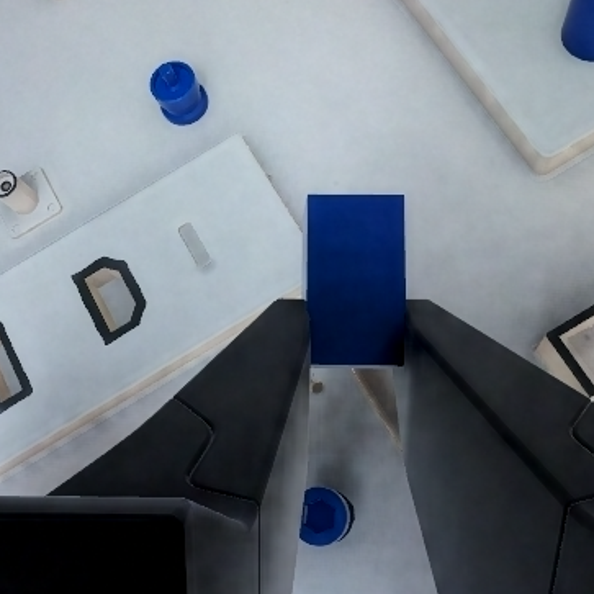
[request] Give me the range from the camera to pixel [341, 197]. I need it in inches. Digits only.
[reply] 4.0
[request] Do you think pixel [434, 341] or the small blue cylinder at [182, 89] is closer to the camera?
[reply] pixel [434, 341]
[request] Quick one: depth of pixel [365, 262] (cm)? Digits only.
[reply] 10.1
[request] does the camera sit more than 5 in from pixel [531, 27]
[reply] Yes.
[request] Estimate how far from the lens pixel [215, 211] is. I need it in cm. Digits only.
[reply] 23.2
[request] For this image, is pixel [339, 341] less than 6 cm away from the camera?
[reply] No.
